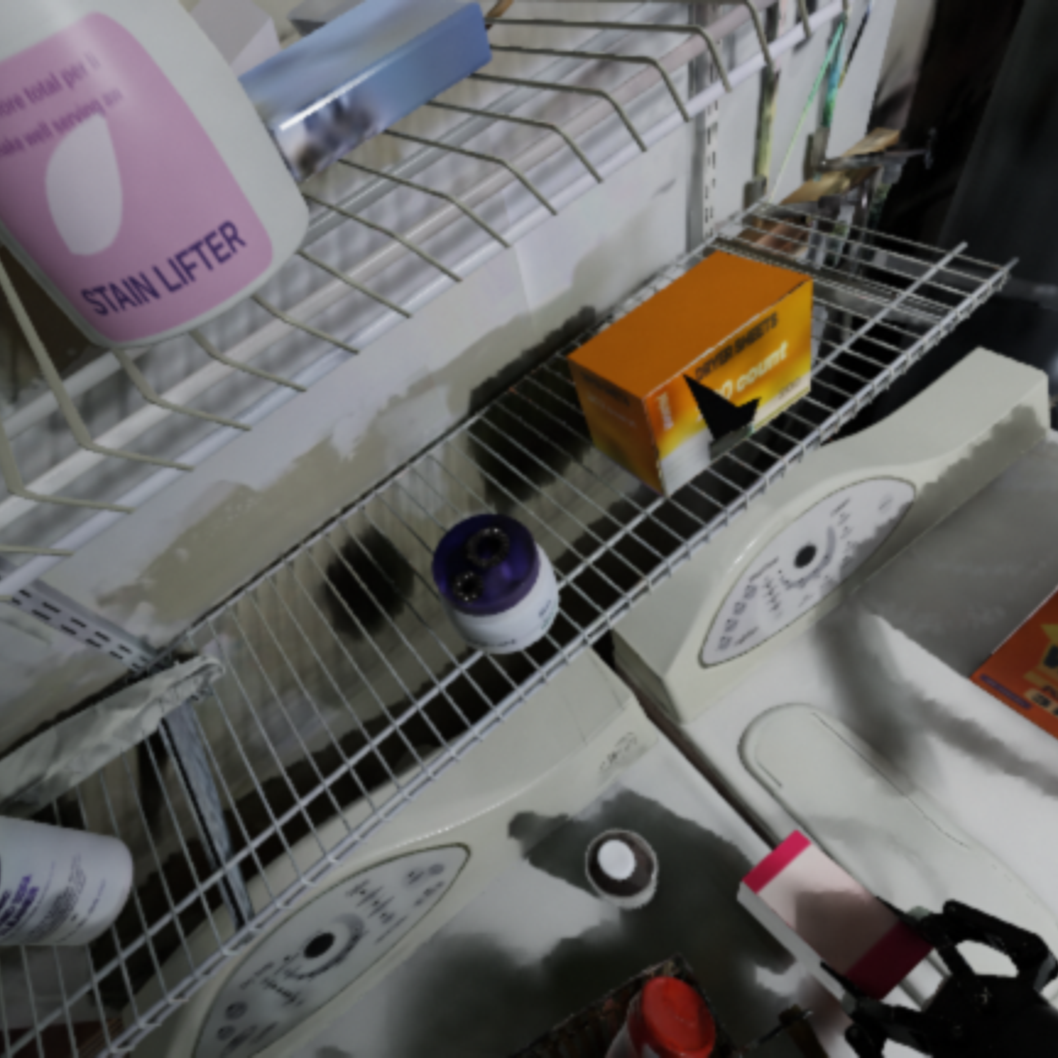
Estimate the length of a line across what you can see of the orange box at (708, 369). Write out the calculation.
Physical size ≈ 15.8 cm
Edge pixels: (655, 294), (753, 433)
Size in pixels = sqrt((753 - 655)^2 + (433 - 294)^2) = 170 px
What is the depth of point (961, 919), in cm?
42.9
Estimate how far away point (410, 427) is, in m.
0.725
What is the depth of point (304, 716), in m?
0.934
